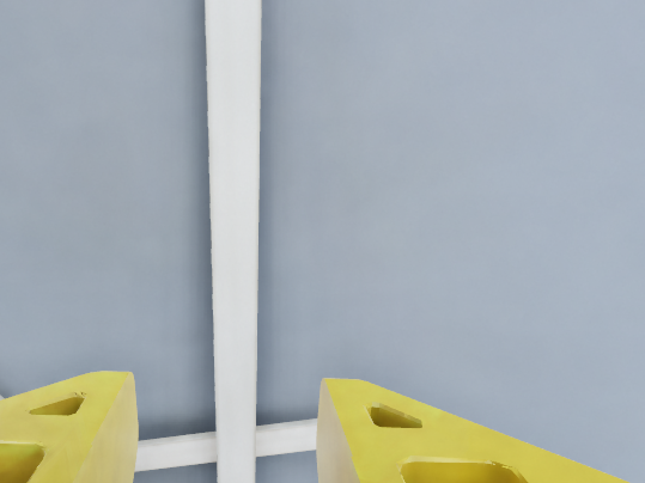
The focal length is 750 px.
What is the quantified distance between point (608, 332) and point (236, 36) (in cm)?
7.3

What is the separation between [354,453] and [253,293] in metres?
0.038

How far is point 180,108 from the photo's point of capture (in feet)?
0.310

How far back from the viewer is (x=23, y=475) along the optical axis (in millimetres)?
74

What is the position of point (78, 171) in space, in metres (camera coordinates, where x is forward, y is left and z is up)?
(0.098, 0.033, 0.010)

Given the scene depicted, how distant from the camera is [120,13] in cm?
8.7

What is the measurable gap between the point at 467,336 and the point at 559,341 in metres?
0.014

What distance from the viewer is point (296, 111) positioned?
0.316 feet

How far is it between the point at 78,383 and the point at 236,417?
0.038 meters

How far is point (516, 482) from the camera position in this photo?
0.239 ft

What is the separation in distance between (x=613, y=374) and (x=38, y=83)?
98 millimetres

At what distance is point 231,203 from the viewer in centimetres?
9.9

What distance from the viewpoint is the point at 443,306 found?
11.6 cm

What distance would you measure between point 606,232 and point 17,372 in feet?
0.302

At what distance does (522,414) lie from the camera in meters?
0.130

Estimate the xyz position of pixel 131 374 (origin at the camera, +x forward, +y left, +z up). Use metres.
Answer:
(0.091, 0.024, -0.017)

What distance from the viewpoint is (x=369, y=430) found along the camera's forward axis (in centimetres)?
7.9

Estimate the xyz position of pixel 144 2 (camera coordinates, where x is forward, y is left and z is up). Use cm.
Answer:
(8.7, 2.1, 2.8)
